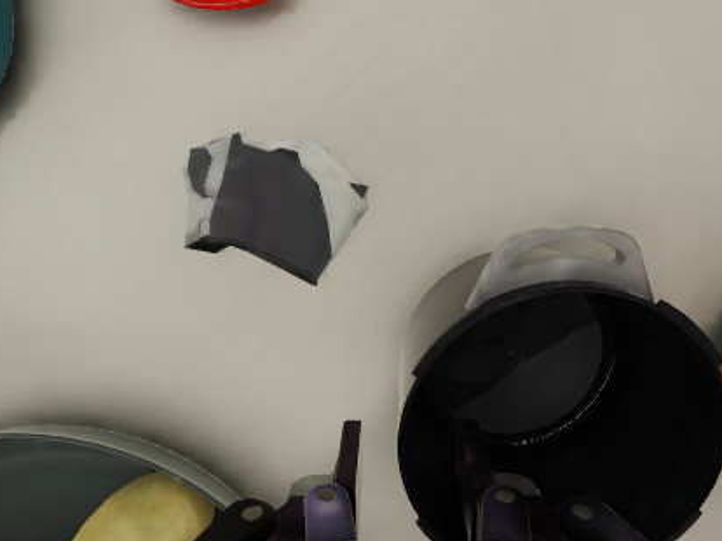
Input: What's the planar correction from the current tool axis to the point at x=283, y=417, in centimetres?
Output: left: 6.1, then down: 3.3
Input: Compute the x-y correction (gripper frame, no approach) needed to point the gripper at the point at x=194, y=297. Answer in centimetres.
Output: left: 9.9, then up: 3.1
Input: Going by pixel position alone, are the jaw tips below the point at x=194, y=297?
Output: yes
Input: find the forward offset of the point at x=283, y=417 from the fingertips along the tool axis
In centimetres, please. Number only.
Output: 7.5
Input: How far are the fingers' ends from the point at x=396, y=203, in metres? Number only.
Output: 0.106
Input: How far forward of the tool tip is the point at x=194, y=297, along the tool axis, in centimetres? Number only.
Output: 7.4
